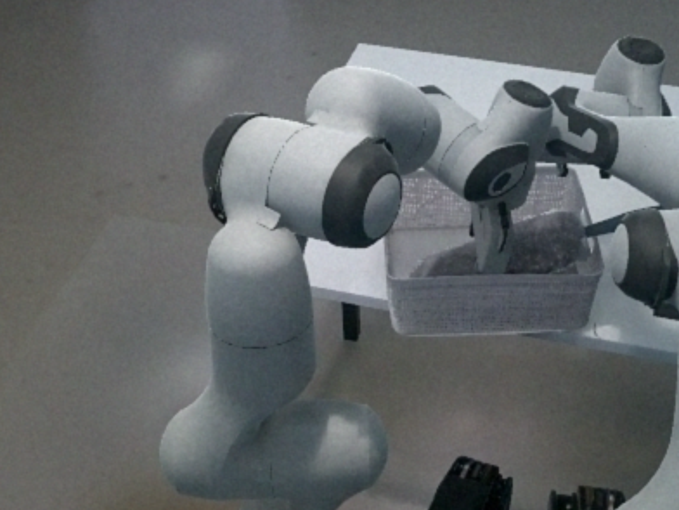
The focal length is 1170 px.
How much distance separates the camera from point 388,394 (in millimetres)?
2787

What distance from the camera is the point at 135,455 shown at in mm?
2681

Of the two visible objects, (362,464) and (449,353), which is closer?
(362,464)

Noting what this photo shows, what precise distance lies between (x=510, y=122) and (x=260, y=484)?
22.21 inches

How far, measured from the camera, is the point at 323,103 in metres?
1.22

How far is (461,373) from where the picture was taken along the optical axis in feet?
9.28

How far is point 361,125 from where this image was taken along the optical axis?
1199mm

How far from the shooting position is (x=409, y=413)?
2739mm

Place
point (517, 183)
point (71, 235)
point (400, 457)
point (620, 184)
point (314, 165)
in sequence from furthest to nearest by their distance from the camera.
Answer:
point (71, 235)
point (400, 457)
point (620, 184)
point (517, 183)
point (314, 165)

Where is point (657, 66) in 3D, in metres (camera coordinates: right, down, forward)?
(0.444, -0.263, 1.617)

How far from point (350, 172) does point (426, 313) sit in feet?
2.41

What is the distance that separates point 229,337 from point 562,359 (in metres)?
1.80

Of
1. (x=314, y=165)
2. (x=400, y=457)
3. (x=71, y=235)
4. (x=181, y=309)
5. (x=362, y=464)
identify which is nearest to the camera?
(x=314, y=165)

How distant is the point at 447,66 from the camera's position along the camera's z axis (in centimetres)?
246.7

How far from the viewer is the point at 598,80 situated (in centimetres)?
168.3

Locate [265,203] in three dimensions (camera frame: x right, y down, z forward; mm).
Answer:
(-73, -51, 1167)

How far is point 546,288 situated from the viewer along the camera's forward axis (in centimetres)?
179.0

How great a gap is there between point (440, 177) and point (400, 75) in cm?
96.5

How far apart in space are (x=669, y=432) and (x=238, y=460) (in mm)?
1650

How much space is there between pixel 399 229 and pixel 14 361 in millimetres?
1293

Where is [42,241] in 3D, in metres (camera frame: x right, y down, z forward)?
(-0.823, -0.036, 3.271)

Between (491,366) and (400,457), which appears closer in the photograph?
(400,457)

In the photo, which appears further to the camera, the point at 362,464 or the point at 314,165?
the point at 362,464
